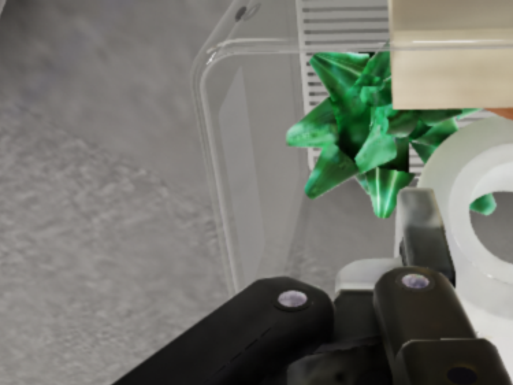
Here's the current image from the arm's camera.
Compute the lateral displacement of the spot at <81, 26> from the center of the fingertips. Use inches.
left by 4in
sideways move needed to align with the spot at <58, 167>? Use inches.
left by 5in
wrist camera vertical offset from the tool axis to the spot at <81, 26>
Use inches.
up by 1in
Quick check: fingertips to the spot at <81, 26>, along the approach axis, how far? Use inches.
about 3in
